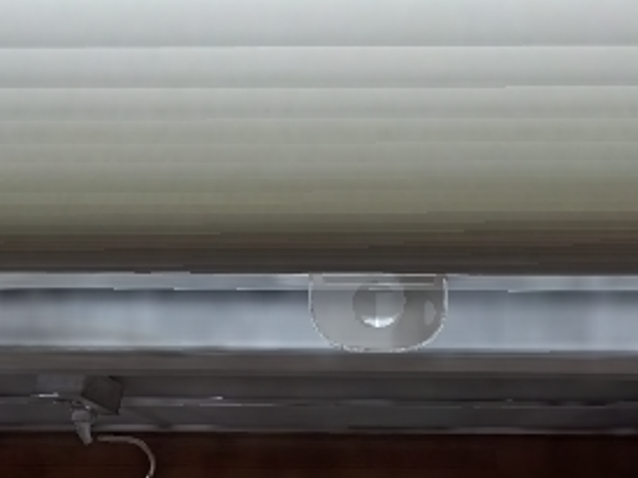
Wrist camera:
(1) How far is pixel (319, 107) from where the picture was taken?
[A] 0.03 meters [B] 0.13 meters [C] 0.06 meters
Solution: [B] 0.13 meters
(2) Does pixel (5, 82) or pixel (8, 254) sit farther from the camera?
[A] pixel (8, 254) [B] pixel (5, 82)
Solution: [A] pixel (8, 254)
(3) How far off is pixel (26, 103) from whoever took this picture?
[A] 0.14 meters [B] 0.25 meters
Solution: [A] 0.14 meters
(4) What depth does the camera see pixel (379, 205) at?
[A] 0.29 meters [B] 0.50 meters [C] 0.16 meters [D] 0.09 meters
Solution: [C] 0.16 meters
